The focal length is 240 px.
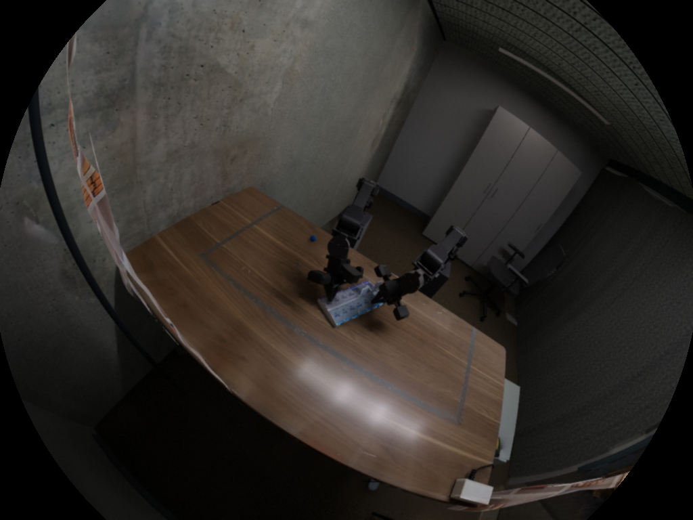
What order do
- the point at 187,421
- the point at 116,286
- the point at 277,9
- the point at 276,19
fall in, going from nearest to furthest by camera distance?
the point at 277,9 < the point at 276,19 < the point at 116,286 < the point at 187,421

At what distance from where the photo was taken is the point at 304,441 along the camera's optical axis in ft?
1.561

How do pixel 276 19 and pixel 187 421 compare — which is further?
pixel 187 421

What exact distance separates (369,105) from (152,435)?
268.4 cm

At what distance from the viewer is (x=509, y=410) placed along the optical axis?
1.275 meters

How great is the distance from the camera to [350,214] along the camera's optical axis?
0.715m

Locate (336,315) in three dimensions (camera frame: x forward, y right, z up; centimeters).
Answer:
(74.7, -3.3, -17.4)

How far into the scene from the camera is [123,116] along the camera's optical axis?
1.232 ft

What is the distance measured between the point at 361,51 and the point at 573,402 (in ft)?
9.374

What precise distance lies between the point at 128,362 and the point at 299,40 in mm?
1717

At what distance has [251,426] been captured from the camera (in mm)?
1067

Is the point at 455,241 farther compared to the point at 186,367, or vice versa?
the point at 186,367

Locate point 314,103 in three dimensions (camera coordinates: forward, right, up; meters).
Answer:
(1.117, -0.173, 0.842)

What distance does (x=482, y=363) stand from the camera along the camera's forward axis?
32.40 inches

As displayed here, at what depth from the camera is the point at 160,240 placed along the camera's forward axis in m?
0.719

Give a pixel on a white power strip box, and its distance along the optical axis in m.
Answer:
[465, 489], 0.408 m

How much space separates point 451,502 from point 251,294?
904mm

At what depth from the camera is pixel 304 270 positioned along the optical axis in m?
0.868
